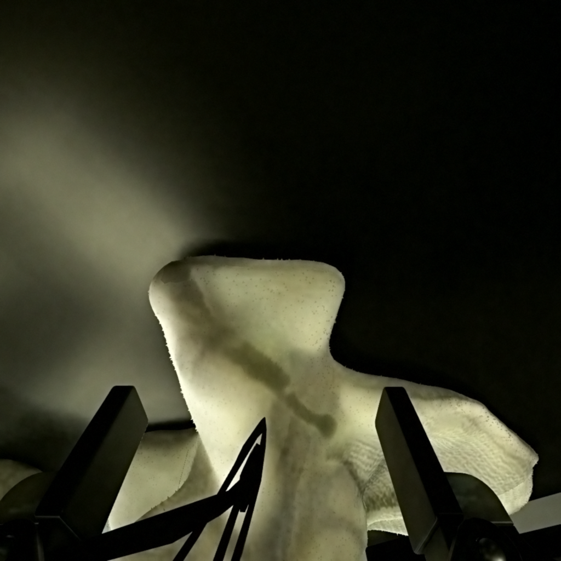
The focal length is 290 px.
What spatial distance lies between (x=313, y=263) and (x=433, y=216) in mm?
53

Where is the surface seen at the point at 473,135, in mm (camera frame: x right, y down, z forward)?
(69, -52, 103)

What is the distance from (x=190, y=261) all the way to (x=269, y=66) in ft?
0.24

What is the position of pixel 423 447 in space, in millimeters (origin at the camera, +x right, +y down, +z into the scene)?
(39, 46, 79)

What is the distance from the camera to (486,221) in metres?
0.12

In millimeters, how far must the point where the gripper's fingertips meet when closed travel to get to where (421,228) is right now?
90

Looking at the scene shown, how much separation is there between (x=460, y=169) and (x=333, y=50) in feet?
0.20

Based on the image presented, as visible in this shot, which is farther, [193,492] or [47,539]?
[193,492]

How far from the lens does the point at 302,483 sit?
0.425ft

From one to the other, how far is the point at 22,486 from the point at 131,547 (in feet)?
0.11

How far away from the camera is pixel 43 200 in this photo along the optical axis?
11.5 centimetres

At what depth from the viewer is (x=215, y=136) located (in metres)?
0.10

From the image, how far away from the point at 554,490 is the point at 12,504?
14.12 inches

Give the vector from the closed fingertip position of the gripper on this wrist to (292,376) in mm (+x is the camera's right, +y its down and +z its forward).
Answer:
(12, 3, 9)

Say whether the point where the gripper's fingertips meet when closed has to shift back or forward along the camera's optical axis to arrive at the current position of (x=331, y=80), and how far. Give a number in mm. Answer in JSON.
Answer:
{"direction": "back", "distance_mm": 20}

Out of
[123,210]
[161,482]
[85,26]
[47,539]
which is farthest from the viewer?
[161,482]

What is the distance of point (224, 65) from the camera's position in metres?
0.09

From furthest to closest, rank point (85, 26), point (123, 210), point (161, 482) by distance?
point (161, 482), point (123, 210), point (85, 26)

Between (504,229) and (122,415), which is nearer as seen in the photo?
(122,415)

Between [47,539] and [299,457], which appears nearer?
[47,539]

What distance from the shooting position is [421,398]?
0.15 metres

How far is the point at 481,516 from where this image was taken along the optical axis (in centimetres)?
6.8

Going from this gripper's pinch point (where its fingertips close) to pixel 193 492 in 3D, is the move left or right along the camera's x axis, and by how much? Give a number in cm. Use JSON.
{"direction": "left", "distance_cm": 3.2}

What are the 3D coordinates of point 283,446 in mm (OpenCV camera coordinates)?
(1, 67, 116)

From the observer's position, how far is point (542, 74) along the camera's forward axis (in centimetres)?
9.4

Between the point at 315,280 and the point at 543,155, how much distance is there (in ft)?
0.31

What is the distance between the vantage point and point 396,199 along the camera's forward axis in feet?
0.38
